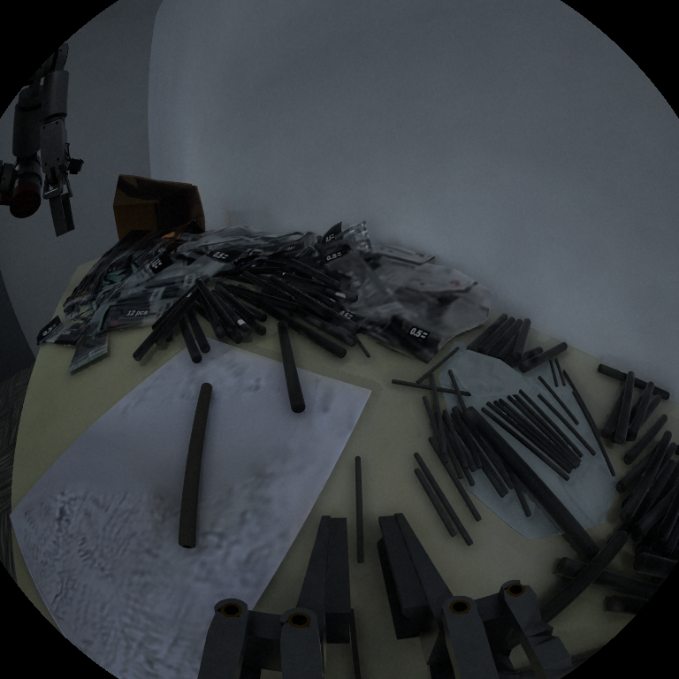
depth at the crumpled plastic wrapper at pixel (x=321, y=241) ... 19.1 inches
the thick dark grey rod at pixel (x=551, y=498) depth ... 4.6 inches
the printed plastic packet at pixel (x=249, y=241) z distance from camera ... 21.5 inches
